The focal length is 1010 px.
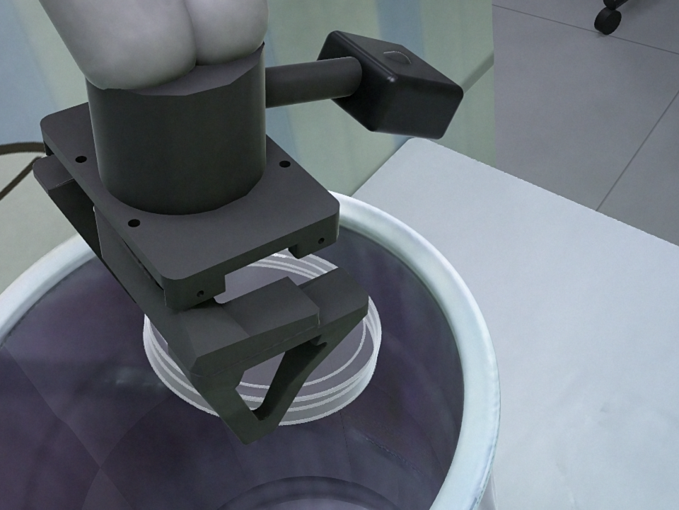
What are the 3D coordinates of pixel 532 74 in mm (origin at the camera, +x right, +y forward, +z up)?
(410, 2162, 383)

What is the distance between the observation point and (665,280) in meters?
0.837

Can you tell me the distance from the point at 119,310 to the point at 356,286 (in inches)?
10.18

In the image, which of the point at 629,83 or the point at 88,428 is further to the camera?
the point at 629,83

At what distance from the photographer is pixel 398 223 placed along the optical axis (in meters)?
0.503

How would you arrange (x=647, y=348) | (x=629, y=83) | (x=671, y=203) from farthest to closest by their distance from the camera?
(x=629, y=83) → (x=671, y=203) → (x=647, y=348)

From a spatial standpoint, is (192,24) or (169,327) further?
(169,327)

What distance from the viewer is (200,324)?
0.307 metres

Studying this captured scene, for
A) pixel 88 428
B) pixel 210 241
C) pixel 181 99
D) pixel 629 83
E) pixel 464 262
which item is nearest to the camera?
pixel 181 99

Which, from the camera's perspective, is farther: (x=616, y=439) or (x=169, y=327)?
(x=616, y=439)

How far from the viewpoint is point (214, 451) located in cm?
67.1

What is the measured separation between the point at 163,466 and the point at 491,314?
32.0 cm

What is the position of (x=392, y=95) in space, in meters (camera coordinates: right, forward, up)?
(0.019, 0.354, 0.056)

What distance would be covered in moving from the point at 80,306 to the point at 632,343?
453 millimetres

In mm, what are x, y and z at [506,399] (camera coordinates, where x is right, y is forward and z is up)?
(129, 782, -112)

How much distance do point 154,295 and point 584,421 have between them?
516 mm

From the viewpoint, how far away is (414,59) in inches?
15.17

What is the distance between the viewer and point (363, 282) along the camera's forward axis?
543mm

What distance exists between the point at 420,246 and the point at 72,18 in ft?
0.809

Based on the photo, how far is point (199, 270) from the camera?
30.2 cm

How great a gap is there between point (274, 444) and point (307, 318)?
0.383 m

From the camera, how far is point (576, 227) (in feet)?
2.912

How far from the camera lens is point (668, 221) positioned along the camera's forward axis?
1.845m
